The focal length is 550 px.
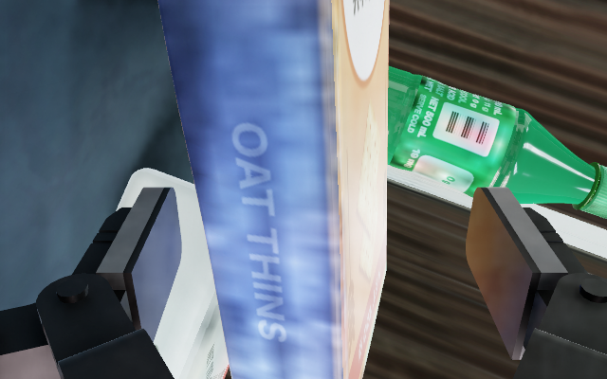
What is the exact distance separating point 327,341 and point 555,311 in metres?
0.078

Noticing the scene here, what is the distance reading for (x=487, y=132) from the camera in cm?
32.9

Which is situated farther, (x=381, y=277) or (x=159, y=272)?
(x=381, y=277)

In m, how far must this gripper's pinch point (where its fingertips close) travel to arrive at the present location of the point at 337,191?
0.009

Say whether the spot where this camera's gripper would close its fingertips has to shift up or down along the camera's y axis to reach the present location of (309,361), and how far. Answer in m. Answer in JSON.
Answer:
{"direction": "down", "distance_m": 0.045}

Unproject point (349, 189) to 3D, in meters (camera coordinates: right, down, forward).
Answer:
(0.012, 0.000, 0.148)

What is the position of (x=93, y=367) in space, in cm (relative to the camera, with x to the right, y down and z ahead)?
(-2.8, 2.4, 7.4)

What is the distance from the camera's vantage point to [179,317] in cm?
17.4

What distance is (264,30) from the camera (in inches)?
4.74

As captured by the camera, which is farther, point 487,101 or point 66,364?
point 487,101

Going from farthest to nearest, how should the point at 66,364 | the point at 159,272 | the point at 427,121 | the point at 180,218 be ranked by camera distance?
1. the point at 427,121
2. the point at 180,218
3. the point at 159,272
4. the point at 66,364

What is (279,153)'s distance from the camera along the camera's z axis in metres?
0.134

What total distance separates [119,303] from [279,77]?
0.061 m

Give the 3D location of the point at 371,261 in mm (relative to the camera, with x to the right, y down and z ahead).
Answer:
(25, 26, 201)

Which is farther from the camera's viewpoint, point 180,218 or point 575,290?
point 180,218

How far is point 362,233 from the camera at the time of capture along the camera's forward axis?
176mm

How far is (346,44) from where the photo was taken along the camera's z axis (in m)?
0.130

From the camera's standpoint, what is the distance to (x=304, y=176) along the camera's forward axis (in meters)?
0.136

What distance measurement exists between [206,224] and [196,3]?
0.195 feet

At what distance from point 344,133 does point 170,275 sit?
54 mm

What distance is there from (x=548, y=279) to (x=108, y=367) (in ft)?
0.255

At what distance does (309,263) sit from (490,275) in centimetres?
4.7

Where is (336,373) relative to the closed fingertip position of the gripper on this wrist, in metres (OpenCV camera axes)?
(0.004, 0.048, 0.021)

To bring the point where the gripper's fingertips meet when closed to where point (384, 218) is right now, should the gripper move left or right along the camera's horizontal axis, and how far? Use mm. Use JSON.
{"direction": "right", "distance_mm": 29}

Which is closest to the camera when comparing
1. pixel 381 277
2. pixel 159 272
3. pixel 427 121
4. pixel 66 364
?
pixel 66 364

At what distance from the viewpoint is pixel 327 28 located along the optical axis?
0.117 metres

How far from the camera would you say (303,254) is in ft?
0.482
